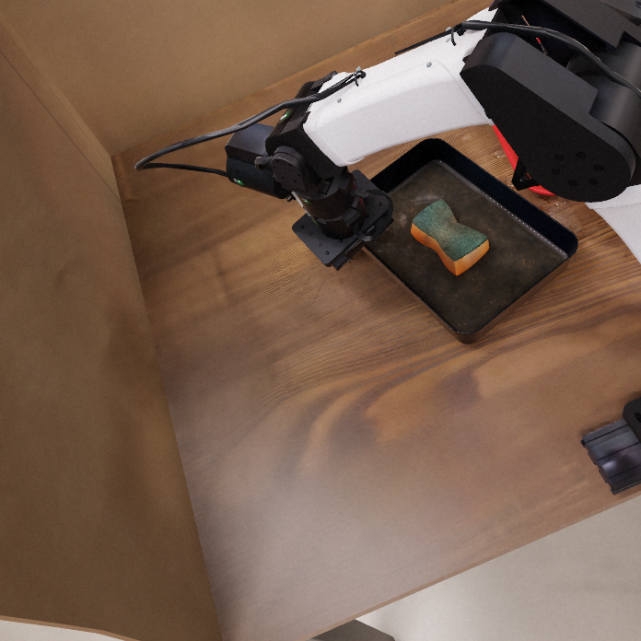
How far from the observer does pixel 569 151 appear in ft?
1.270

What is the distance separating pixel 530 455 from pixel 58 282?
0.521 meters

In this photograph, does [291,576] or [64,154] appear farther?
[64,154]

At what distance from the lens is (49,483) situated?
47.8cm

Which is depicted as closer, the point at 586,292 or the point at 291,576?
the point at 291,576

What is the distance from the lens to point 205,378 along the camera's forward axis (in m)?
0.825

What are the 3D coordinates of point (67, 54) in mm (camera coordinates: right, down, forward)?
(-370, -389, 929)

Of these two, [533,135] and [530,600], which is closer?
[533,135]

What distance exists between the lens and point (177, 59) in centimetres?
98.6

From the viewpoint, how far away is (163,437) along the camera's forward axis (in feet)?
2.465

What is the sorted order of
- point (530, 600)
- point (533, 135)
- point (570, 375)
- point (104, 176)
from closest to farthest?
point (533, 135), point (570, 375), point (104, 176), point (530, 600)

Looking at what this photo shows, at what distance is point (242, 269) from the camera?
897 millimetres

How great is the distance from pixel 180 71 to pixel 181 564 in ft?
2.412

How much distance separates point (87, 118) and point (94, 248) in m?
0.330

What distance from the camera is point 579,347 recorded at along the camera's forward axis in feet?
2.370

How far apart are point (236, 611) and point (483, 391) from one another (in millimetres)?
356

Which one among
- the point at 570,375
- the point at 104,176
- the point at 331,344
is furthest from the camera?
the point at 104,176

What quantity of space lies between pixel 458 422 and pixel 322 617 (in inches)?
9.76

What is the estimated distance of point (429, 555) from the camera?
2.152 feet

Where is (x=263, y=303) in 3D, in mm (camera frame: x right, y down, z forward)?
(-76, -23, 860)

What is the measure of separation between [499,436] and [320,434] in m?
0.200

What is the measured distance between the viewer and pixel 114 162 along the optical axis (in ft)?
3.541

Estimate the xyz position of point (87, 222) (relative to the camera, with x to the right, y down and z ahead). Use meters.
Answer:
(-0.300, -0.127, 0.823)
